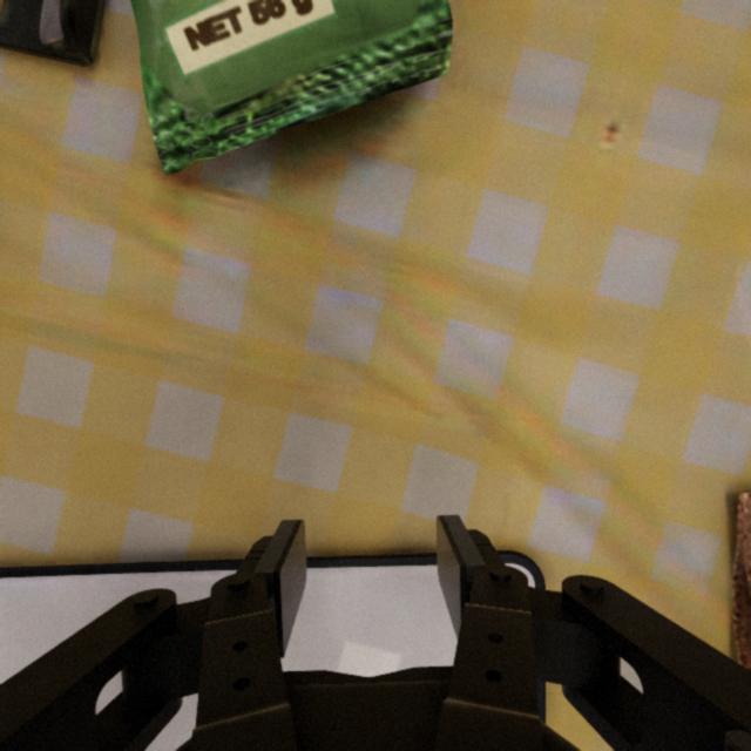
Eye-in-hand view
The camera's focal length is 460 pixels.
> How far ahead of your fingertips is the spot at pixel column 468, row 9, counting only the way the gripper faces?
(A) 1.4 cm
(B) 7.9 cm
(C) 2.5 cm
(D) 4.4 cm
D
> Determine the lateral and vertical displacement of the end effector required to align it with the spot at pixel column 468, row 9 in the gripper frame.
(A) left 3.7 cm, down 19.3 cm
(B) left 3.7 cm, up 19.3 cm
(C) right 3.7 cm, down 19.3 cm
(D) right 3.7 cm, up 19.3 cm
D
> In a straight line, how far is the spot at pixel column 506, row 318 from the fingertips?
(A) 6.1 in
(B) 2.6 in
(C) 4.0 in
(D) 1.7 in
C
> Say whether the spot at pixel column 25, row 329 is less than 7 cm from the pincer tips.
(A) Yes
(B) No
B
